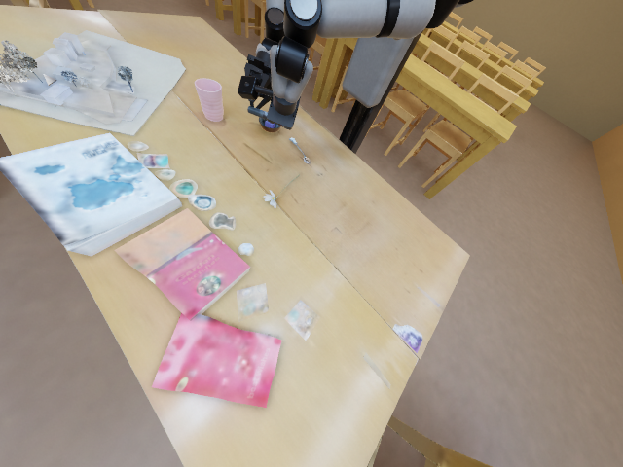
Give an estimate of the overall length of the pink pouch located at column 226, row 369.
206 mm
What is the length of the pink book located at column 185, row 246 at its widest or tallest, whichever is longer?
226 mm
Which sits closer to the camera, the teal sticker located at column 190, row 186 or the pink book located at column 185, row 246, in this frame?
the pink book
